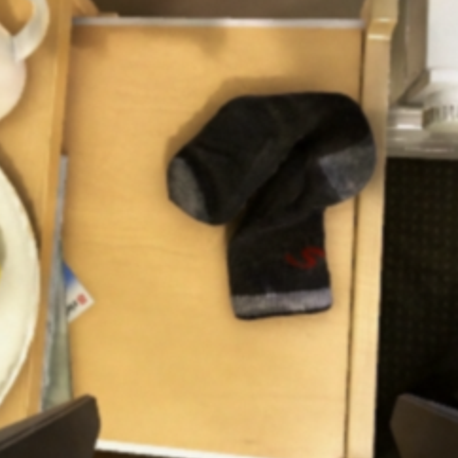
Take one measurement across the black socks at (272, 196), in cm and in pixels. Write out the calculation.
Physical size ≈ 16.1 cm
Endpoints: (266, 94), (280, 315)
Size in pixels = sqrt((280 - 266)^2 + (315 - 94)^2) = 221 px
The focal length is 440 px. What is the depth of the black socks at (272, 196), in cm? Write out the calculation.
Distance = focal length * physical size / size in pixels = 440 * 16.1 / 221 = 32.1 cm
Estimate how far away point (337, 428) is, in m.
0.324
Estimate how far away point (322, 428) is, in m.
0.325
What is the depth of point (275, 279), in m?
0.325
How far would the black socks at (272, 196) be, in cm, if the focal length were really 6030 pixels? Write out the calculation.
Distance = focal length * physical size / size in pixels = 6030 * 16.1 / 221 = 439.3 cm
